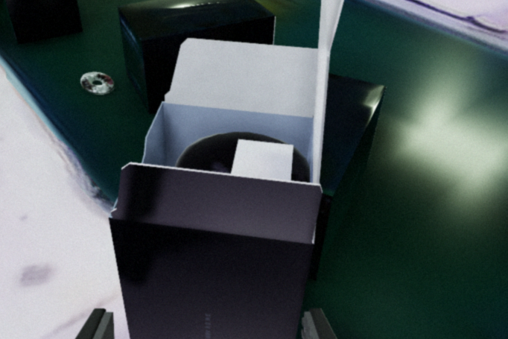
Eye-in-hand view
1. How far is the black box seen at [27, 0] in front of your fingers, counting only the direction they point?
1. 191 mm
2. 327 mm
2. 327 mm
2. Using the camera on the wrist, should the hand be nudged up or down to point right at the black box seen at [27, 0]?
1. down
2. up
2. up
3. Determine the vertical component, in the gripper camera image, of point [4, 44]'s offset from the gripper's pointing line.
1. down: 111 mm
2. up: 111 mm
2. up: 111 mm
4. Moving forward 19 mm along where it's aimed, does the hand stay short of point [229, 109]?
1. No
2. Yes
2. Yes
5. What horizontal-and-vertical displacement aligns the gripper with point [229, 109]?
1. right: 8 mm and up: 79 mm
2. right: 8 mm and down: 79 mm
1. right: 8 mm and up: 79 mm
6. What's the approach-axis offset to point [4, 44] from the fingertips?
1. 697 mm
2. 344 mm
2. 344 mm
